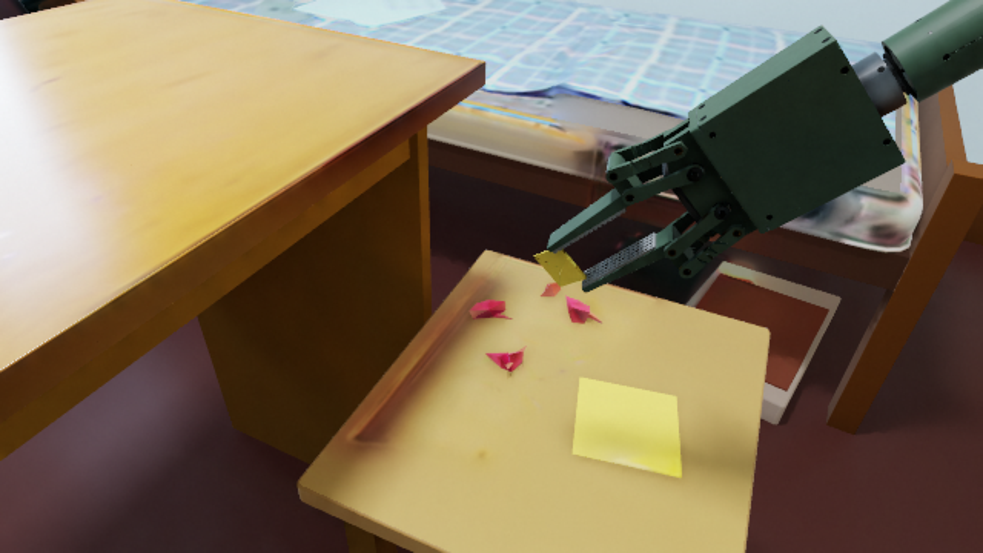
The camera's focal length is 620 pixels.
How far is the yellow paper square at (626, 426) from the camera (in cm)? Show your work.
True size ≈ 9.9 cm
Endpoints: (576, 416), (678, 437)
Apparent size = √((678 − 576)² + (437 − 416)²) = 104 px
Distance = focal length × true size / apparent size = 620 × 9.9 / 104 = 59.0 cm
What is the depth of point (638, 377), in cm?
66.2
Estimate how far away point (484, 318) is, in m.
0.728
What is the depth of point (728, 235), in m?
0.437
